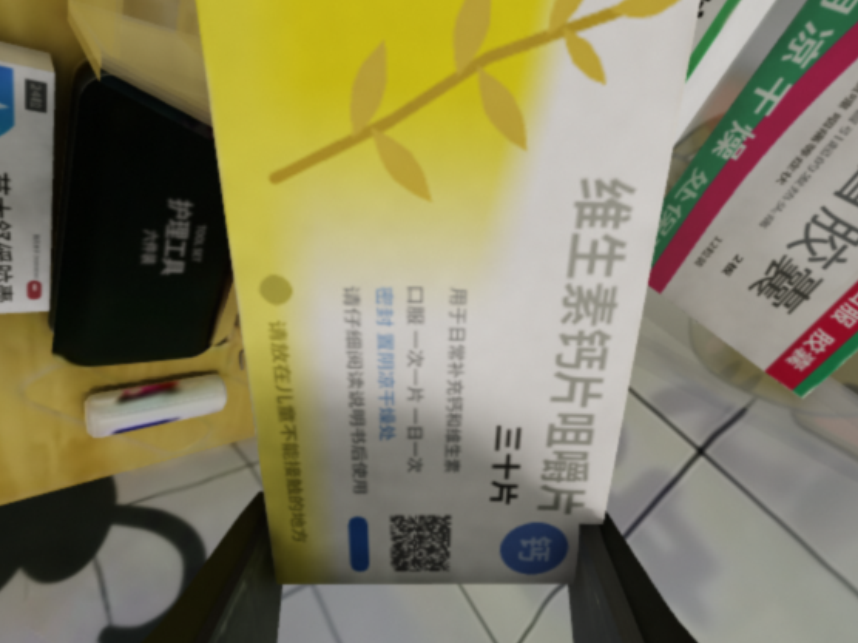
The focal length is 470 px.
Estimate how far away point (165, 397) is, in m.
0.341
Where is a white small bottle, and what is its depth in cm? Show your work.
Pixel: (133, 410)
Edges: (151, 384), (159, 423)
Apparent size = sqrt((159 - 151)^2 + (423 - 384)^2) = 40 px
True size: about 2.9 cm
Distance from the camera = focal length * true size / apparent size = 470 * 2.9 / 40 = 34.1 cm
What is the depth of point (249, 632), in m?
0.081
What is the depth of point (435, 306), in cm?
7.2
